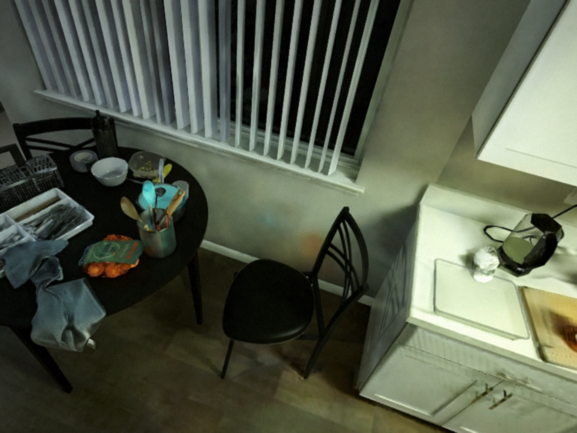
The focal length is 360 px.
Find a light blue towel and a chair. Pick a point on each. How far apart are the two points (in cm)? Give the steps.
Light blue towel: pixel (58, 328), depth ≈ 122.6 cm
Chair: pixel (288, 310), depth ≈ 169.3 cm
Offset across the image ≈ 77.7 cm
Depth offset = 169.3 − 122.6 = 46.7 cm
Total distance = √(offset across the image² + depth offset²) = √(77.7² + 46.7²) = 90.7 cm
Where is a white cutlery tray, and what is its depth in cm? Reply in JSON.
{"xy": [33, 203], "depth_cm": 158.2}
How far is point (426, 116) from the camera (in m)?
1.45
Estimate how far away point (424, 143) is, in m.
1.52
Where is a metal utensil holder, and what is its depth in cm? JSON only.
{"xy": [165, 245], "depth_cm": 145.5}
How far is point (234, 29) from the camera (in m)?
1.60
